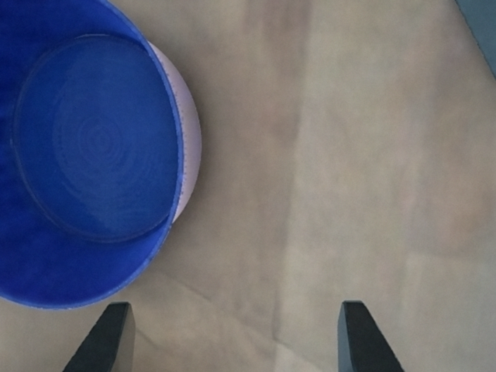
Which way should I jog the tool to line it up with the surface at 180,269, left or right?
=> Left for the surface at 180,269.
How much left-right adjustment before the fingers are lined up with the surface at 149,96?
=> It's 0.04 metres left.
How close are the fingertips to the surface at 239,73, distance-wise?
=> Estimated at 0.12 metres.
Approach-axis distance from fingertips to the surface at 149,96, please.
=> About 0.12 metres.
